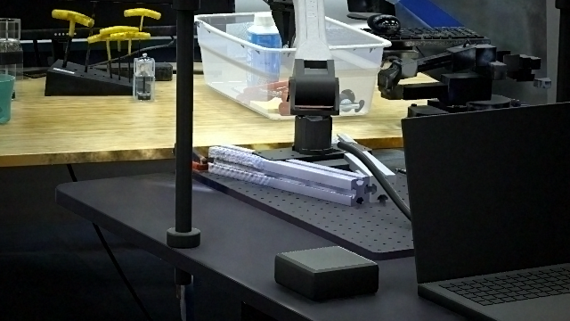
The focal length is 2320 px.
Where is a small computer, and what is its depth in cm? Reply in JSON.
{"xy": [300, 270], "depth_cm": 321.7}
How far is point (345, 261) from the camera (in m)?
3.242
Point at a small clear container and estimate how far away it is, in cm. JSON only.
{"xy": [143, 78], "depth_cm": 441.2}
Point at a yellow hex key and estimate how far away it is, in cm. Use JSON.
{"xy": [93, 39], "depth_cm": 447.1}
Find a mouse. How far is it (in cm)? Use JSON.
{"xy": [389, 22], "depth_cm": 482.7}
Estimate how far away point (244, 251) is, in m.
3.464
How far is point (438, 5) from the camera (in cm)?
519.9
